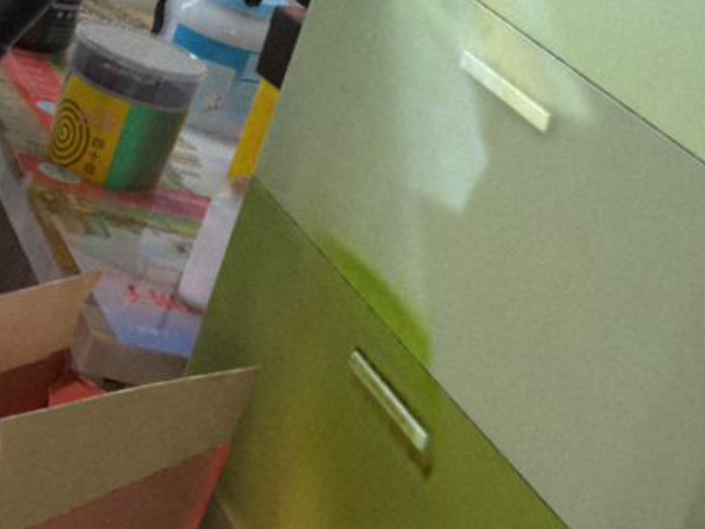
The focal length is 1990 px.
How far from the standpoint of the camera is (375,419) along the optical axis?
1316 mm

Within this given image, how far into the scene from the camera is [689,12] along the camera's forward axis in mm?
1092

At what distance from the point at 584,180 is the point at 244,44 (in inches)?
45.00

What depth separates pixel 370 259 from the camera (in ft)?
4.45

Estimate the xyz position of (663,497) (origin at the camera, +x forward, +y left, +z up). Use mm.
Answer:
(1047, -164, -123)

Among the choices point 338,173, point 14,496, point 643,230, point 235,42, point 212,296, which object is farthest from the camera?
point 235,42

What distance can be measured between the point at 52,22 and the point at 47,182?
1.499 feet

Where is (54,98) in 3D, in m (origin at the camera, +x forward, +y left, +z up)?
(2.194, 0.328, 0.183)

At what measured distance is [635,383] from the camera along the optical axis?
3.553 feet

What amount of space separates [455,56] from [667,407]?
337mm

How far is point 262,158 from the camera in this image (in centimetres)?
152.6

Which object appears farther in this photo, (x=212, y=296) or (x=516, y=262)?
(x=212, y=296)

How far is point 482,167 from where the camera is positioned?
4.099ft

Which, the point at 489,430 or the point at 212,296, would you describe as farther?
the point at 212,296

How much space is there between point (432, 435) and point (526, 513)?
0.386 ft

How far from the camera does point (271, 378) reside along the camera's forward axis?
1.46m

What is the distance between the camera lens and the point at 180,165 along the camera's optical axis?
2134 millimetres
